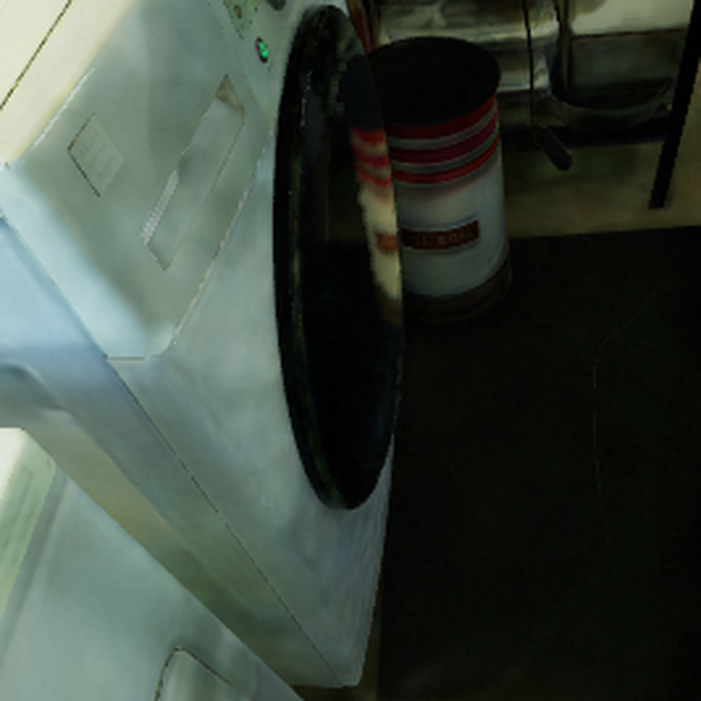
The point at x=174, y=316 sits 453 millimetres from the camera.
In camera coordinates, the point at x=484, y=90 has a depth of 1176 millimetres.
The depth of the point at x=521, y=292 minus the depth of the point at x=413, y=185 comes out to 275 millimetres.
The camera is separated from the washing machine near x=342, y=153 by 683 millimetres.
Seen from the camera, the point at x=389, y=363 lies at a depth of 924 millimetres.
Judging by eye, the point at x=699, y=479 is 1211 millimetres from the camera.
The scene depth at the point at x=678, y=500 is 1195 millimetres.
